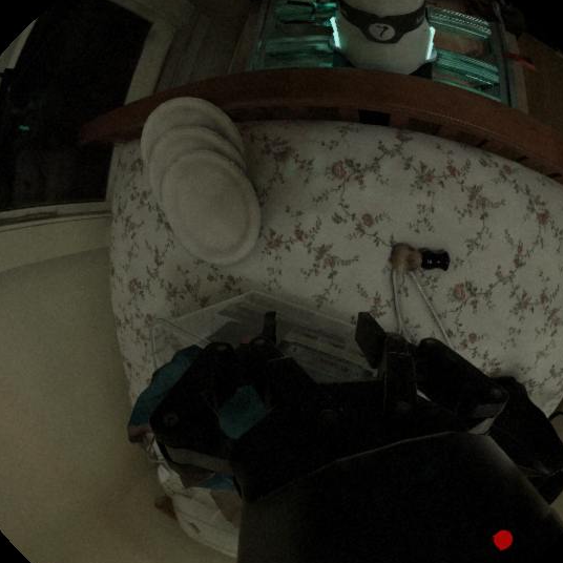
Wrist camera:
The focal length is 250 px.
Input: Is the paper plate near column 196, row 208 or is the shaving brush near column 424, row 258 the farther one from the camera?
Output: paper plate
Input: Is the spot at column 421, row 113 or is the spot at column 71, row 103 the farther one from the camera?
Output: spot at column 71, row 103
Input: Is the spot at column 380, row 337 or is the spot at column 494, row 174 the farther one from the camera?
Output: spot at column 494, row 174
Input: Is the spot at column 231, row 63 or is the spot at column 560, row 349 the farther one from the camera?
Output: spot at column 231, row 63
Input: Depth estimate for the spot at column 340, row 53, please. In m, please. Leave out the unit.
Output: 0.305
